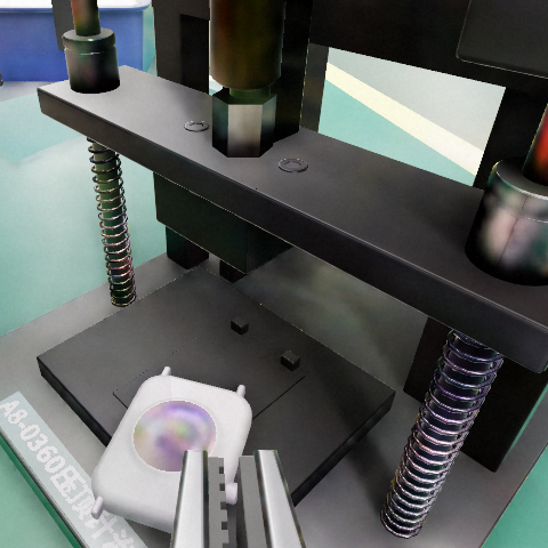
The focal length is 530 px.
What planar nudge makes the fingers point straight at the spot at pixel x=325, y=538 (m)?
right: 0.030m and down: 0.046m
fingertips to the spot at pixel x=325, y=538, forward component along the gripper's axis only (m)?
about 0.032m
